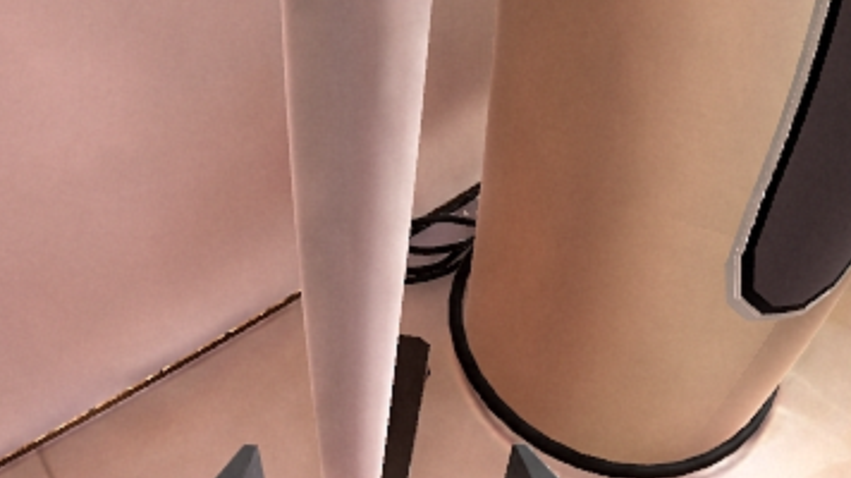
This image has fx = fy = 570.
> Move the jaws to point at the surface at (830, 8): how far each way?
200 mm to the right, then 101 mm up.
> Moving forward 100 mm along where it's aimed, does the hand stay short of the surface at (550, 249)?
Yes.
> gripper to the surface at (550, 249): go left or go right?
Right.
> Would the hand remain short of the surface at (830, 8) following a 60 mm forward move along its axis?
Yes.
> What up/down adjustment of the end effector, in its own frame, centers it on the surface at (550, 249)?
85 mm down.
